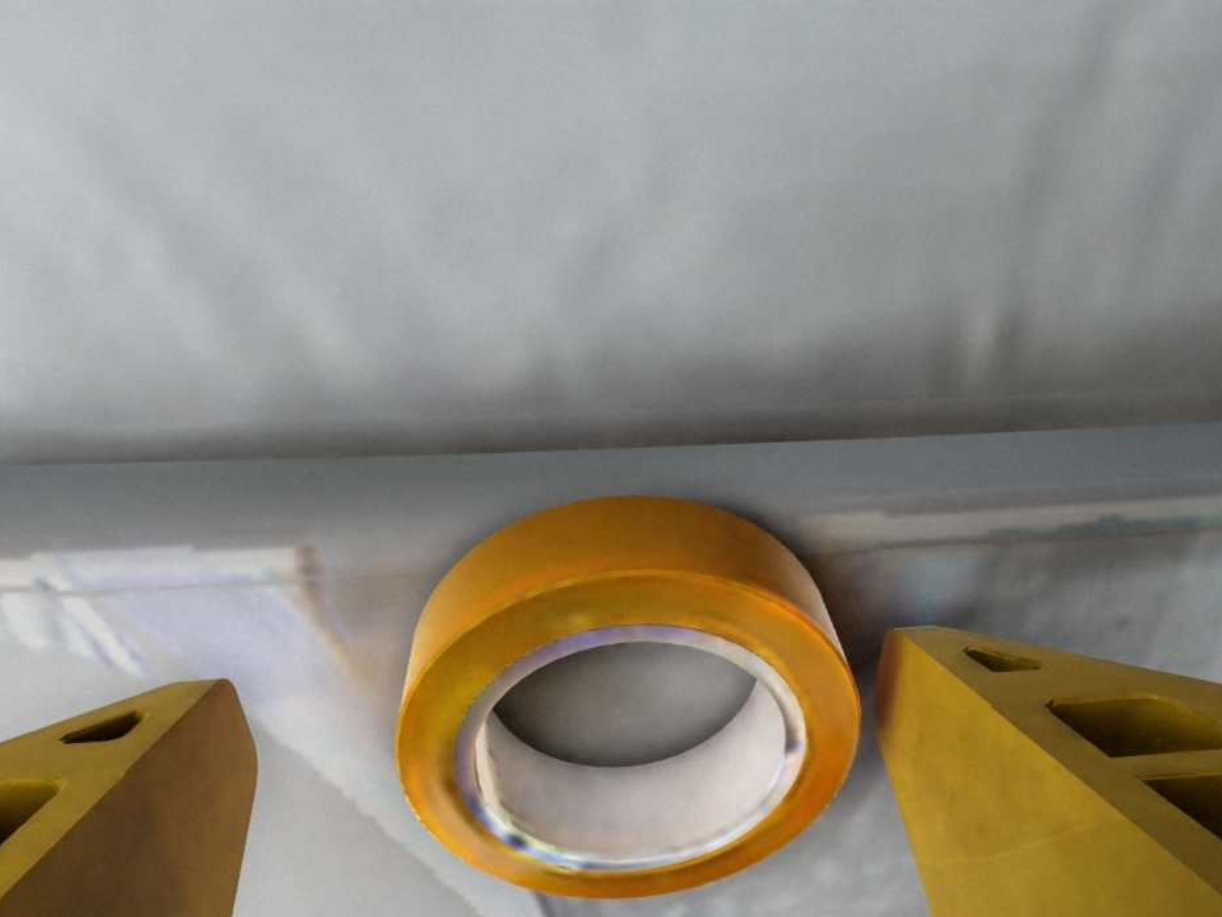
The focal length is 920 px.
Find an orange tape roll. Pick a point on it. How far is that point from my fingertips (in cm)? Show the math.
Where the fingertips would meet: at (567, 692), depth ≈ 9.9 cm
Orange tape roll: at (447, 735), depth ≈ 9.1 cm
Ahead = object depth - fingertip depth = 9.1 - 9.9 = -0.8 cm
Right of the fingertips ≈ -1.2 cm
Down from the fingertips ≈ 0.3 cm
Total distance = √(ahead² + right² + down²) = √((-0.8)² + (-1.2)² + 0.3²) = 1.5 cm
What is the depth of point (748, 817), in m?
0.10
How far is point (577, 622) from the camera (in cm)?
8.4
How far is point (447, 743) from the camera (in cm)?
9.2
